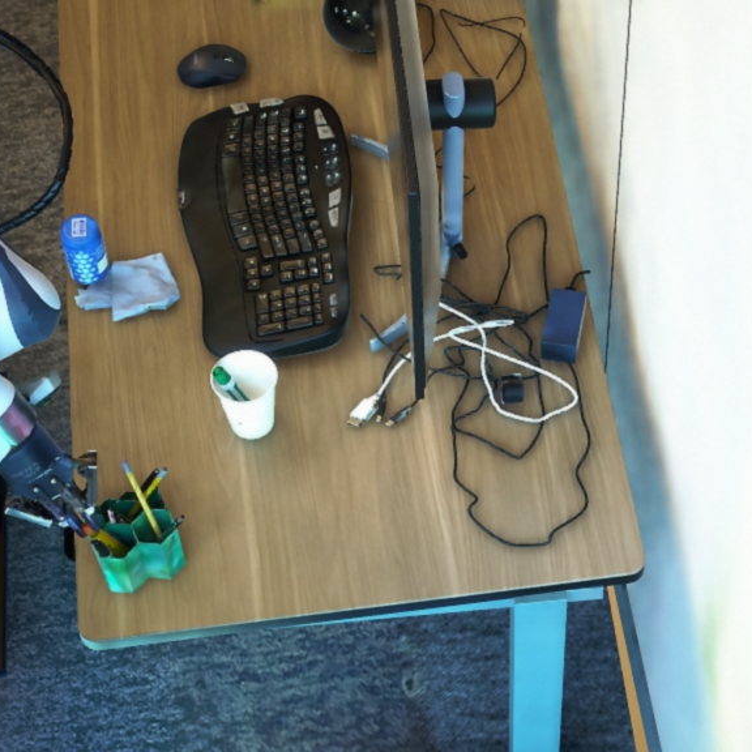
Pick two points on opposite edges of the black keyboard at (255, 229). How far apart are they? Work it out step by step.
True size ≈ 24.4 cm
Endpoints: (186, 237), (351, 219)
Apparent size = √((351 - 186)² + (237 - 219)²) = 166 px
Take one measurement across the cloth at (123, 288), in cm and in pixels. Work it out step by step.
True size ≈ 14.2 cm
Endpoints: (75, 300), (173, 277)
Apparent size = √((173 - 75)² + (300 - 277)²) = 101 px
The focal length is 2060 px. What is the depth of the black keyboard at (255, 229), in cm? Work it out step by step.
Depth = focal length × true size / apparent size = 2060 × 24.4 / 166 = 302.8 cm
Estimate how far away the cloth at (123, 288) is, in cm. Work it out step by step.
Depth = focal length × true size / apparent size = 2060 × 14.2 / 101 = 289.6 cm
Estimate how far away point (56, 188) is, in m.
2.379
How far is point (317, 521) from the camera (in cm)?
275.7
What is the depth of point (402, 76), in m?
2.541
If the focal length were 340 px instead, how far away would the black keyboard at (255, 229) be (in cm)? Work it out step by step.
Depth = focal length × true size / apparent size = 340 × 24.4 / 166 = 50.0 cm
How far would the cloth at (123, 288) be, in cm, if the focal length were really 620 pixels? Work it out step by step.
Depth = focal length × true size / apparent size = 620 × 14.2 / 101 = 87.2 cm
